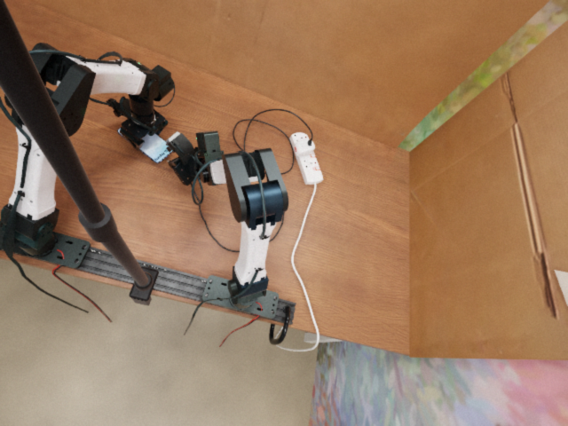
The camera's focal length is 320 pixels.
depth reading for the white socket strip located at (310, 177): 1.095 m
the spot at pixel (351, 216) / the white socket strip located at (310, 177) distance: 0.200 m
which farther the spot at pixel (272, 214) or the spot at pixel (308, 143): the spot at pixel (308, 143)
the spot at pixel (458, 332) distance from lens: 0.833 m
